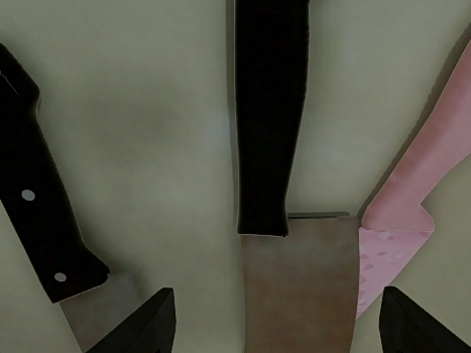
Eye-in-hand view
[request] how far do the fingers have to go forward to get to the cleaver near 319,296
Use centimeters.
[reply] 8.2 cm
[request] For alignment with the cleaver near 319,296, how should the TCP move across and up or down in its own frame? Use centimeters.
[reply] right: 2.2 cm and down: 7.3 cm
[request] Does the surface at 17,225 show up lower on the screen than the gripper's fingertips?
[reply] no
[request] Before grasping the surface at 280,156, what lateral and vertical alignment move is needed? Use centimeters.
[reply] right: 0.1 cm and up: 1.5 cm
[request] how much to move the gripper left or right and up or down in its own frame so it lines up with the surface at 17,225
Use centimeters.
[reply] left: 12.0 cm and down: 2.3 cm
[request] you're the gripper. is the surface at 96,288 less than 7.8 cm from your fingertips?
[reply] no
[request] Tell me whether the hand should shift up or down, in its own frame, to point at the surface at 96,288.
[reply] down
